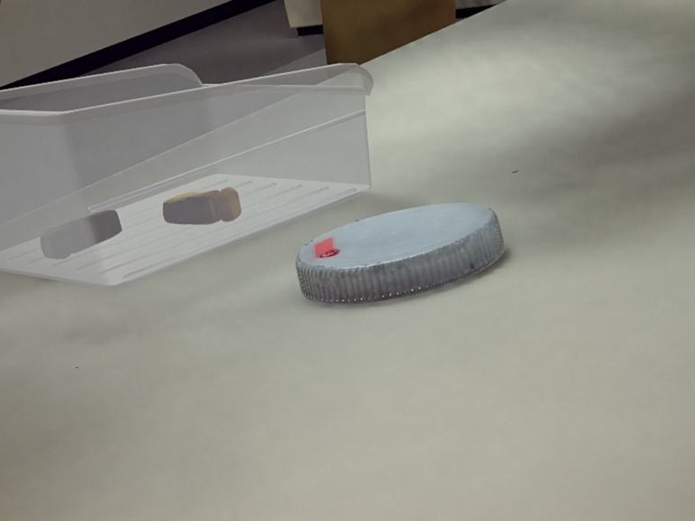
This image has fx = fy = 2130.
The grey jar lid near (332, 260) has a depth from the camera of 0.504 meters.
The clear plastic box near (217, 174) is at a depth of 0.574 meters.
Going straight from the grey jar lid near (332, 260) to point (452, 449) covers 0.124 meters.
